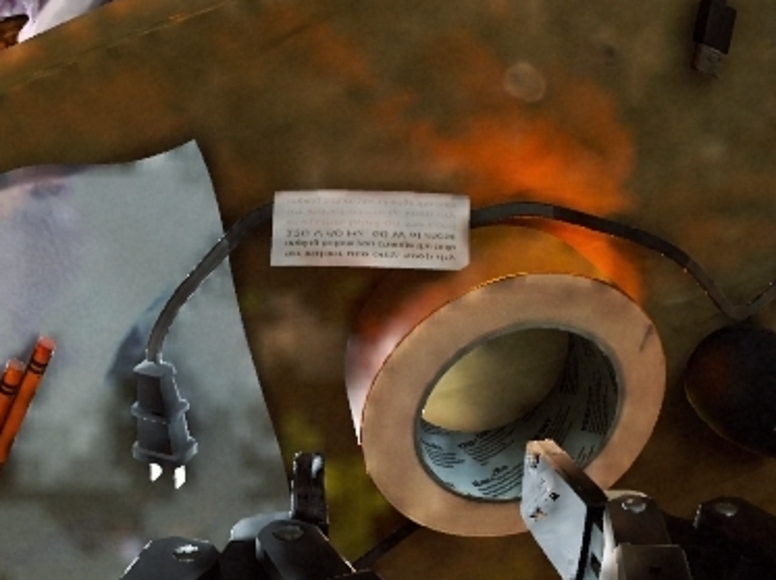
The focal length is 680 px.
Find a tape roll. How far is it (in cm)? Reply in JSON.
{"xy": [412, 333], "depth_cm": 21.7}
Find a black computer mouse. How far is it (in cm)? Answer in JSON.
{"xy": [756, 377], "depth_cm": 26.2}
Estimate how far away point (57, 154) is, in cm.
22.9
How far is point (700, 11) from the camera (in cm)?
20.8
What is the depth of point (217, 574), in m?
0.108
